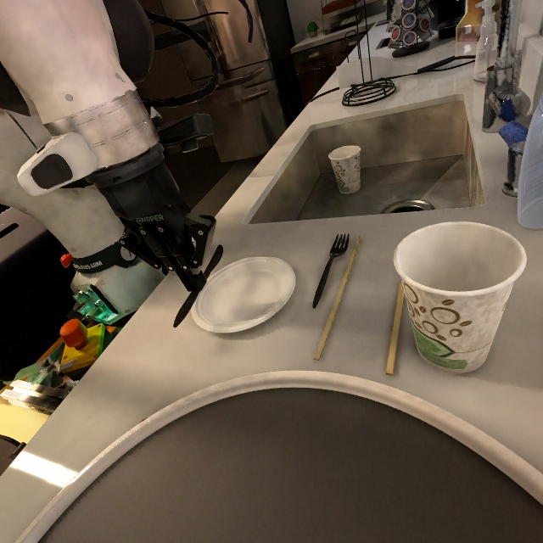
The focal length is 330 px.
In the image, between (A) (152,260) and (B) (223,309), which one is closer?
(A) (152,260)

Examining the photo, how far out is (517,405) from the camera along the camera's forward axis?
0.265 m

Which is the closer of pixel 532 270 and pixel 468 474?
pixel 468 474

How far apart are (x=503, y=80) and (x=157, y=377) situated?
28.60 inches

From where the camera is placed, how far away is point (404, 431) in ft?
0.829

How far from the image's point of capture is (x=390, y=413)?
0.872ft

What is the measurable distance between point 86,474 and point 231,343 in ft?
0.613

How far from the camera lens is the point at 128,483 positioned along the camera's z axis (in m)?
0.286

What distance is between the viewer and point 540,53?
0.587m

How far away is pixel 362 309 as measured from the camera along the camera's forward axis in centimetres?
39.0

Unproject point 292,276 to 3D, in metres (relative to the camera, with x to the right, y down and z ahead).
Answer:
(0.028, 0.006, 0.453)

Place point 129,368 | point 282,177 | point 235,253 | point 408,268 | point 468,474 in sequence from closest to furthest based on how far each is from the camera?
1. point 468,474
2. point 408,268
3. point 129,368
4. point 235,253
5. point 282,177

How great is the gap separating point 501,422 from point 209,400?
0.810 ft

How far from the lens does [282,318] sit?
0.417m

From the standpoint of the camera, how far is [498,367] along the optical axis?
0.958 ft

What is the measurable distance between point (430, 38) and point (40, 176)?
181.0 cm

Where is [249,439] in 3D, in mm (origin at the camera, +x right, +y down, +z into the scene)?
(-19, 143, 284)
